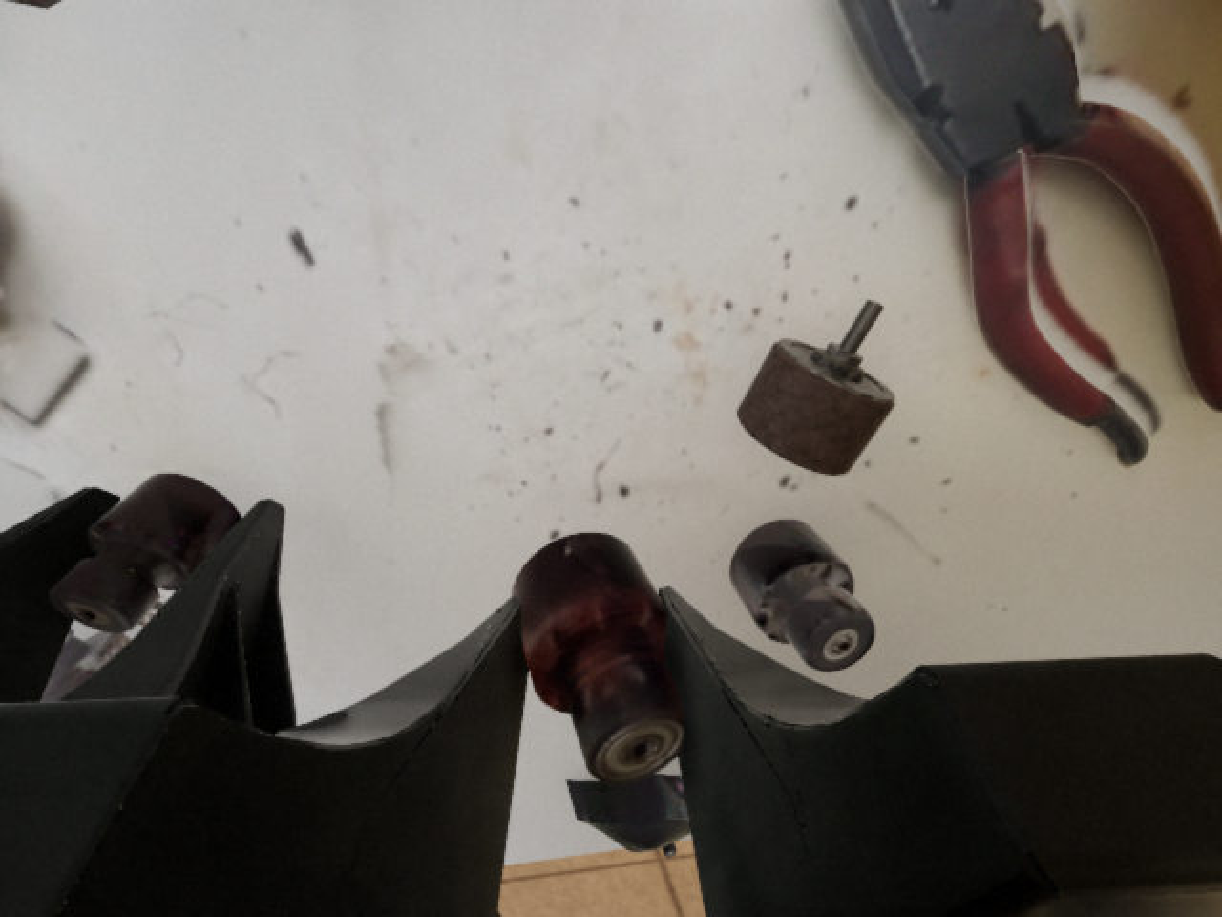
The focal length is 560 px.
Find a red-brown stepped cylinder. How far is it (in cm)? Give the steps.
Location: (617, 621)
Edge pixels: (574, 534), (626, 782)
Apparent span = √((626 - 574)² + (782 - 534)²) = 253 px
True span ≈ 5.3 cm
Depth = focal length × true span / apparent span = 560 × 5.3 / 253 = 11.7 cm
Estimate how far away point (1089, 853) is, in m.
0.024
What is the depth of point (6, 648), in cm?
15.8
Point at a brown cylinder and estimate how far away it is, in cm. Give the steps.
Location: (795, 381)
Edge pixels: (779, 456), (879, 306)
Apparent span = √((879 - 779)² + (456 - 306)²) = 180 px
True span ≈ 4.7 cm
Depth = focal length × true span / apparent span = 560 × 4.7 / 180 = 14.6 cm
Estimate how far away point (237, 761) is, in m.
0.036
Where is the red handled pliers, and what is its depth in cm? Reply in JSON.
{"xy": [946, 85], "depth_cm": 13.1}
